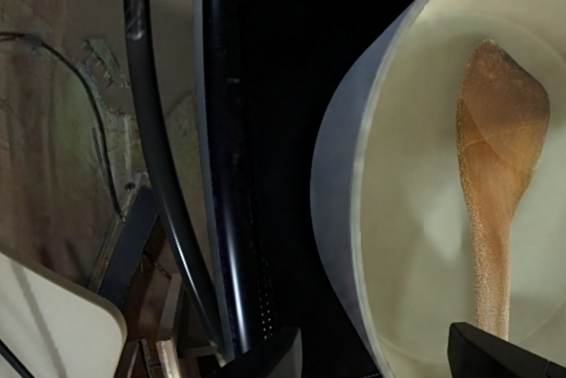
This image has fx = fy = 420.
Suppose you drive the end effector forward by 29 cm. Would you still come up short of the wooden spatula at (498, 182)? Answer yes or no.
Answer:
no
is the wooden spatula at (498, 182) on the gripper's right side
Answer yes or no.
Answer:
yes
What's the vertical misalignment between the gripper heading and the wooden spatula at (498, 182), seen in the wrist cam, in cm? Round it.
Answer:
3 cm up
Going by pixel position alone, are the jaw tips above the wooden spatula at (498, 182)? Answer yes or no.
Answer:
no
